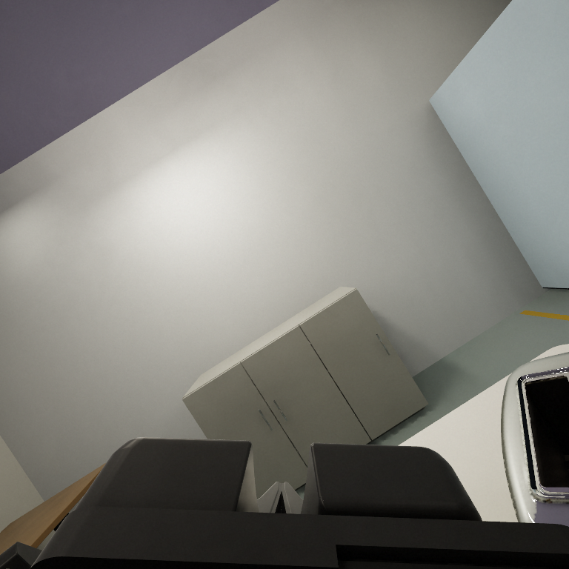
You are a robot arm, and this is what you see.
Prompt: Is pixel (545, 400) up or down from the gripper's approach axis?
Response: Down.

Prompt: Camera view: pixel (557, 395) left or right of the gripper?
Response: Right.

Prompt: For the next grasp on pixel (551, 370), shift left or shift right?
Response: Right.

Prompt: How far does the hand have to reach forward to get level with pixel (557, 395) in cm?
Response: 19.7 cm.

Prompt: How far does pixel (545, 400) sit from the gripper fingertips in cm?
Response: 37.5 cm.

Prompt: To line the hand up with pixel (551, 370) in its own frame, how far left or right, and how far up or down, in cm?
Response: 30.2 cm to the right / 6.7 cm down.

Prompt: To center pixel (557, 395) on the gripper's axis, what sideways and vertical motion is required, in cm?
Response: 30.6 cm to the right / 9.2 cm down.

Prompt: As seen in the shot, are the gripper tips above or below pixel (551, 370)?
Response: Below.

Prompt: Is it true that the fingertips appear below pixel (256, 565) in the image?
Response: No.

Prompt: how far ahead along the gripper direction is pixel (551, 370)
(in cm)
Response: 20.8 cm.

